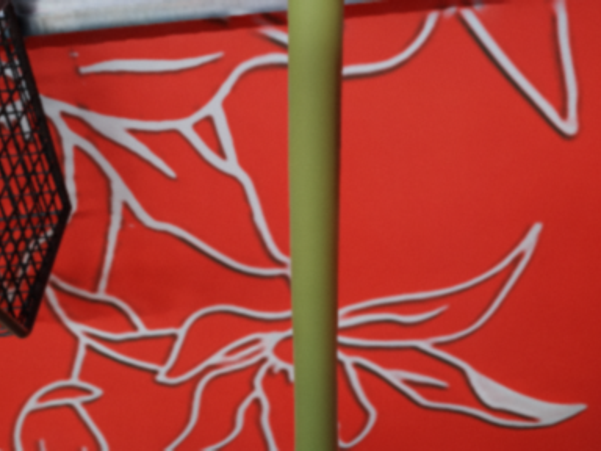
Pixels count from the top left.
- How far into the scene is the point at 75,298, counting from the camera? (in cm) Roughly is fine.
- 51 cm
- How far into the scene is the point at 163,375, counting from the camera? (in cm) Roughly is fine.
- 55 cm
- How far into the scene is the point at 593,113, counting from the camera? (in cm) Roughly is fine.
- 44 cm
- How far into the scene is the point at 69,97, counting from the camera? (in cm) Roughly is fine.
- 44 cm
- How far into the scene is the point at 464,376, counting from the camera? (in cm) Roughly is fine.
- 55 cm
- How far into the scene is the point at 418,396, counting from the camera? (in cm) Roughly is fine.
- 56 cm
